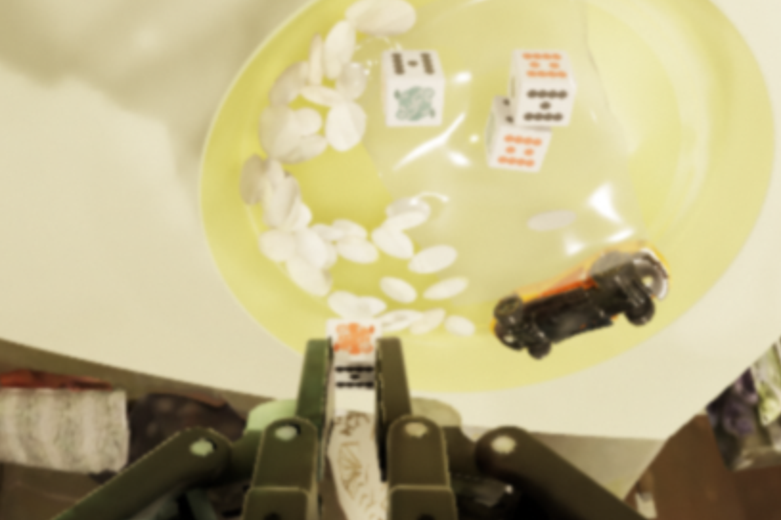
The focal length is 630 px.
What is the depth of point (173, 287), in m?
0.244
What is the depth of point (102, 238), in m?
0.226
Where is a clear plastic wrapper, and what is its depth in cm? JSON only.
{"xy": [496, 138], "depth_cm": 17.2}
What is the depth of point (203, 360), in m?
0.278
